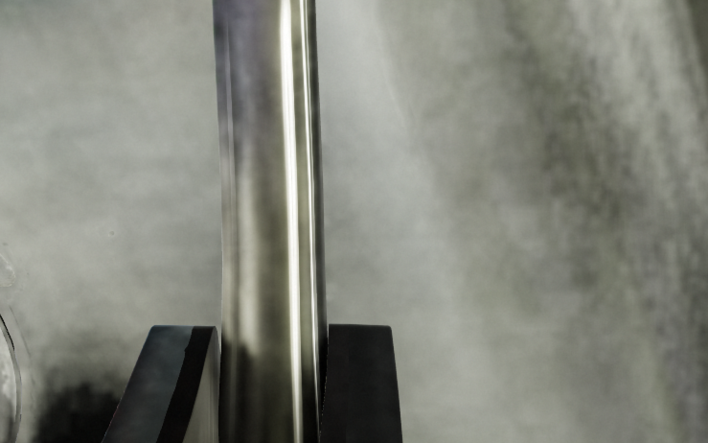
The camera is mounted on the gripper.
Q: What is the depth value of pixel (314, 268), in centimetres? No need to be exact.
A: 8 centimetres
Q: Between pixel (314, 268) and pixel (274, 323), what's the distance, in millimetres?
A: 7 millimetres
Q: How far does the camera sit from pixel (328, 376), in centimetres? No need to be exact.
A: 7 centimetres
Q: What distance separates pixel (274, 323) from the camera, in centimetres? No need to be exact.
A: 8 centimetres
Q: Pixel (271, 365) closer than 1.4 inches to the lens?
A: nope
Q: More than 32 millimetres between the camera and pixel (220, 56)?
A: yep
